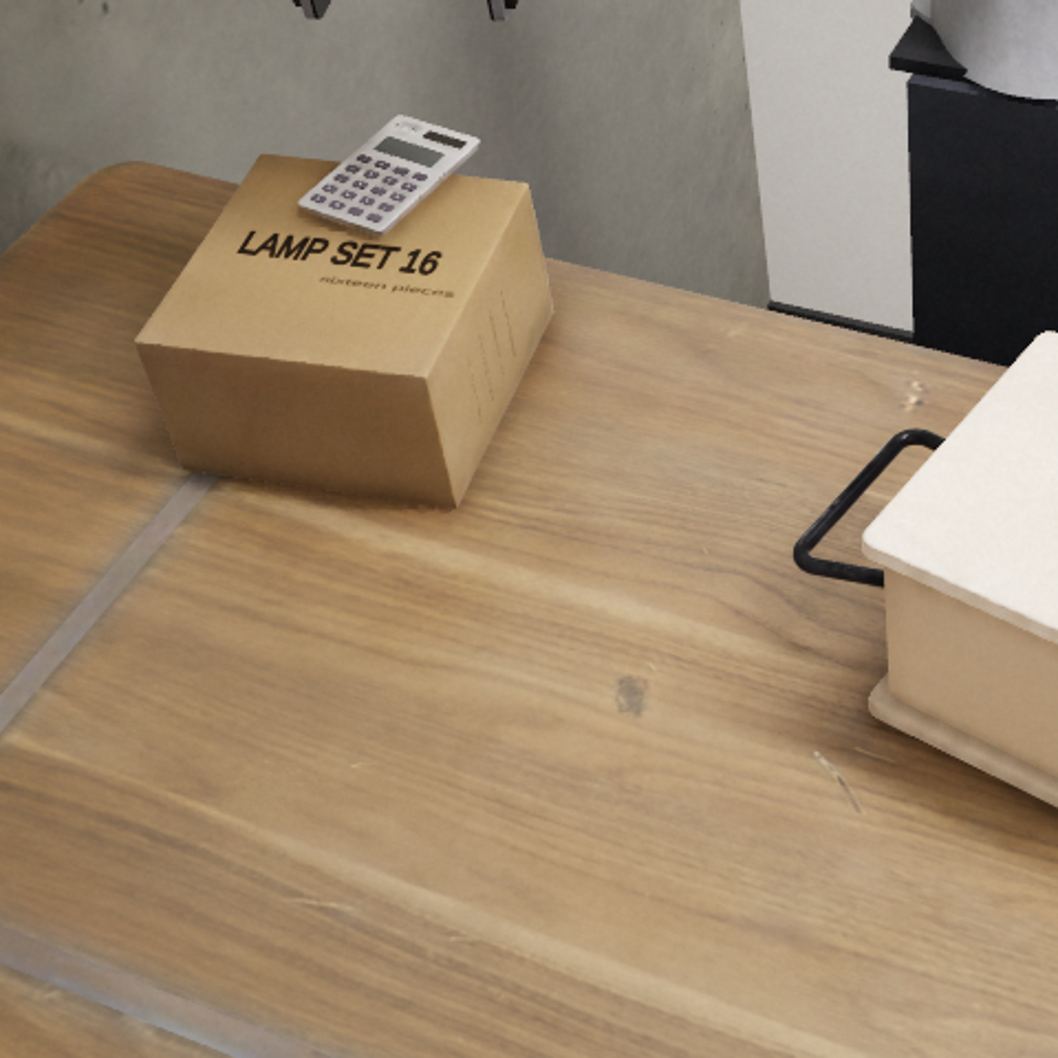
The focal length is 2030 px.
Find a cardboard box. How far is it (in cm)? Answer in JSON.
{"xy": [311, 327], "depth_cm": 96.7}
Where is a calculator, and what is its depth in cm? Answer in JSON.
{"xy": [426, 155], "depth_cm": 104.4}
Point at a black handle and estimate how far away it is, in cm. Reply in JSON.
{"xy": [840, 567], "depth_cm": 87.4}
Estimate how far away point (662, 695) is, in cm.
90.4
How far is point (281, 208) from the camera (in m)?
1.034
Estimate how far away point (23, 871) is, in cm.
86.8
